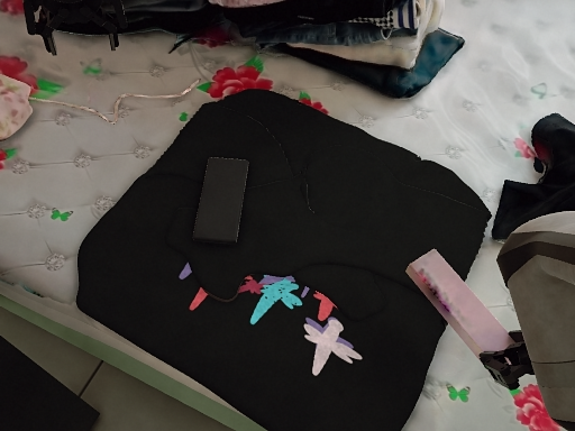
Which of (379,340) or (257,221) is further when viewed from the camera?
(257,221)

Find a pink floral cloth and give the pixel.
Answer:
(16, 106)

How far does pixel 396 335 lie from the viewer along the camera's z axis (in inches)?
31.61

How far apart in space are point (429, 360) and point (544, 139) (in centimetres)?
51.9

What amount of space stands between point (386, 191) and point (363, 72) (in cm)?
28.8

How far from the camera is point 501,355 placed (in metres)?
0.644

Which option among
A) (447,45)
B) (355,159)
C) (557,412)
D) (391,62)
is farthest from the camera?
(447,45)

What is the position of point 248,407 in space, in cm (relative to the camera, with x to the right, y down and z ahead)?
(-5.4, 26.8, 74.3)

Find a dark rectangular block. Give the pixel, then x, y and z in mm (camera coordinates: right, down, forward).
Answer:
(230, 179), at (-98, -63, 924)

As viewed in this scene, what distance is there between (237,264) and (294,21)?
1.580 feet

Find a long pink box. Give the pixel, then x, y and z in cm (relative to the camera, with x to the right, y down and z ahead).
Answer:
(447, 299), at (21.8, 11.4, 72.9)

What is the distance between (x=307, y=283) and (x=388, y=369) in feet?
0.579

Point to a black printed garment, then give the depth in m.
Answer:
(267, 299), 0.826 m

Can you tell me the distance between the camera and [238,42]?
3.742 ft

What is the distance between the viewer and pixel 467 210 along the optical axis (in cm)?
92.2

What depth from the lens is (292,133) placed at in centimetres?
99.7

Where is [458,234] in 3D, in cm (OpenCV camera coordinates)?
(28.7, 3.1, 89.6)

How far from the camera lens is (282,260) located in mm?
855

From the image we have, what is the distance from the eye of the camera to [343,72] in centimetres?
110.5

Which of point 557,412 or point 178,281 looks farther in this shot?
point 178,281

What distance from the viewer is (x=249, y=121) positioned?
1008mm
